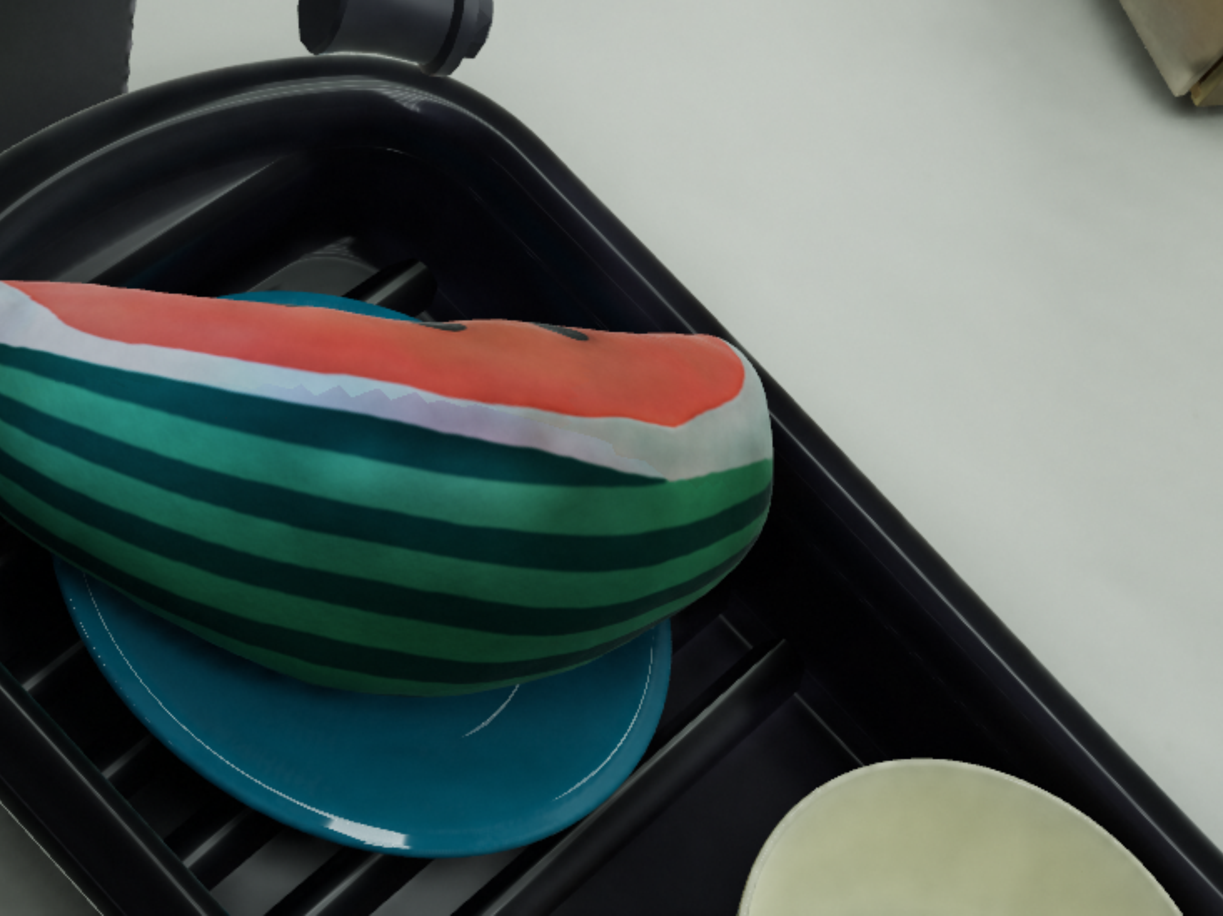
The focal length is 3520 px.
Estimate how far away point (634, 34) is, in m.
0.628
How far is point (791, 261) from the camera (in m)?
0.616
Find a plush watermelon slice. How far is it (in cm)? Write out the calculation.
Position in the image: (112, 427)
Edges: (328, 687), (359, 313)
Apparent span = √((359 − 328)² + (687 − 313)²) = 375 px
Actual span ≈ 5.4 cm
Depth = focal length × actual span ÷ apparent span = 3520 × 5.4 ÷ 375 = 50.7 cm
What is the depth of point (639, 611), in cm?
51.2
